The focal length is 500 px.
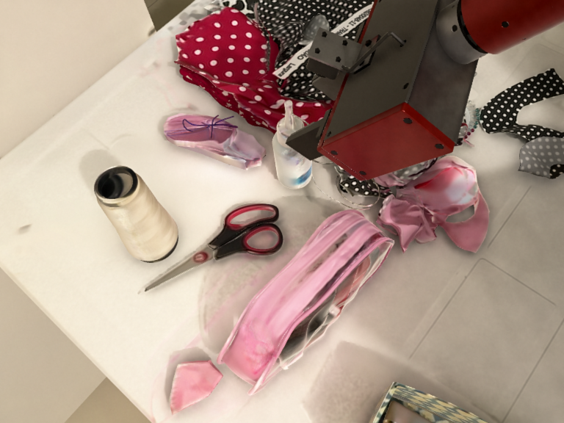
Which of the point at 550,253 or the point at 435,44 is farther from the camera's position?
the point at 550,253

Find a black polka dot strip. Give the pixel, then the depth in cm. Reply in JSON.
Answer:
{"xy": [541, 89], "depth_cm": 56.9}

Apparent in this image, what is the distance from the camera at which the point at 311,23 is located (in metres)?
0.58

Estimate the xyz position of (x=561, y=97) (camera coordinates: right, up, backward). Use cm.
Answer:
(31.7, 13.0, -56.5)

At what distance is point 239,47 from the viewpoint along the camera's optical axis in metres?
0.60

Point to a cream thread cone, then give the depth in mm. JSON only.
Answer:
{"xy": [156, 230], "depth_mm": 465}

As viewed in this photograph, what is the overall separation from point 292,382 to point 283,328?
0.293ft

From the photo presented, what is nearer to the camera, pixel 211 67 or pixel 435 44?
pixel 435 44

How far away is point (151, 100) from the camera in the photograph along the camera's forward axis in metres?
0.60

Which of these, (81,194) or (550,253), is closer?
(550,253)

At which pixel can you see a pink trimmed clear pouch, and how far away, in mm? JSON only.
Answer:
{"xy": [302, 309], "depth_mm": 388}

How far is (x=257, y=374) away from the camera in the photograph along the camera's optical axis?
1.285ft

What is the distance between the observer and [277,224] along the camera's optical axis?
1.705 ft

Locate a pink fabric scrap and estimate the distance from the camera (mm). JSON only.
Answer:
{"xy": [432, 194], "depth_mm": 516}

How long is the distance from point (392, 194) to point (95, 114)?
1.193 feet

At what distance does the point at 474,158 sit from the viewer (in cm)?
53.9

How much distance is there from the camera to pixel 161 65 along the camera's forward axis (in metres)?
0.63

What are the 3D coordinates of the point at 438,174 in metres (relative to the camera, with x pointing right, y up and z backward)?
(0.166, 0.039, -0.527)

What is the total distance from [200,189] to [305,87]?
0.529 feet

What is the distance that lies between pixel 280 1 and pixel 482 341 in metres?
0.46

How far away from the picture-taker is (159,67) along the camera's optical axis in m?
0.63
